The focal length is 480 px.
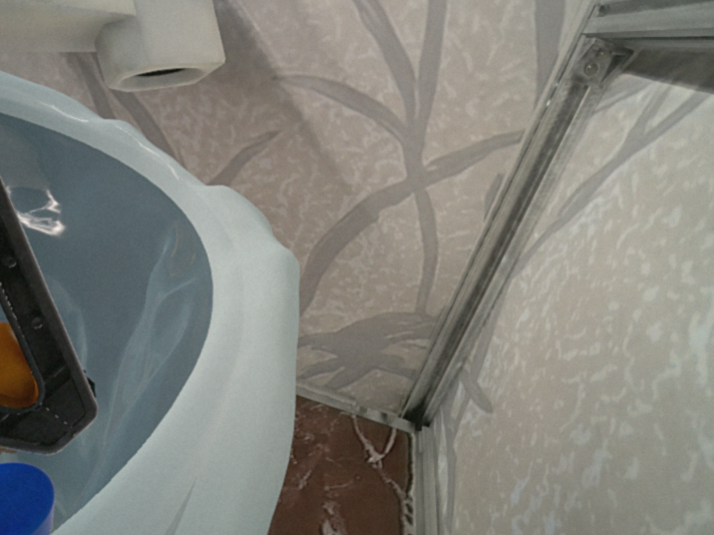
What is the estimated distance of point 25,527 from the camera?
143 millimetres

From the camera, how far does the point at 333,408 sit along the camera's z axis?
18.38 inches

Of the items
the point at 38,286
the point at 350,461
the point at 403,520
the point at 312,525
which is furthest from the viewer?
the point at 350,461

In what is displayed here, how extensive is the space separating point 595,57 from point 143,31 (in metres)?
0.343

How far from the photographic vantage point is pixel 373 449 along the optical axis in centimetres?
43.9

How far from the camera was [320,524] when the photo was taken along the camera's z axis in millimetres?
360

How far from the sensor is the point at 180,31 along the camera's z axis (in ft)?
0.418

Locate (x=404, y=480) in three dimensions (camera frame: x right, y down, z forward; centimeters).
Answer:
(3.9, 18.1, 42.0)

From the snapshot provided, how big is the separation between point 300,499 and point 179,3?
350mm

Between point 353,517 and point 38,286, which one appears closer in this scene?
point 38,286

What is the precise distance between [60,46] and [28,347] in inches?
3.50

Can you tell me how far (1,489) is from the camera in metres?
0.149

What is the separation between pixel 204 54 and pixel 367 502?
0.359m

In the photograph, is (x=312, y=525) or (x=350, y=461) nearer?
(x=312, y=525)

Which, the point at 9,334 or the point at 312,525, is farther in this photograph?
the point at 312,525

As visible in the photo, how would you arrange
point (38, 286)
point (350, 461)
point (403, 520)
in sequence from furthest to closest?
1. point (350, 461)
2. point (403, 520)
3. point (38, 286)

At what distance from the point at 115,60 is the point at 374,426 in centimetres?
40.5

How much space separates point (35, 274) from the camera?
10.5 cm

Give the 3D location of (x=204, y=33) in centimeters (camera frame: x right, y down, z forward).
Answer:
(-4.4, -6.7, 13.2)

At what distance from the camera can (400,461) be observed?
0.437m

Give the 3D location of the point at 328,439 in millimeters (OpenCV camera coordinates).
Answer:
(-27, 152, 432)

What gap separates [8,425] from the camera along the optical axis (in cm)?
11.3

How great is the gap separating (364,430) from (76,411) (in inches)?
14.28
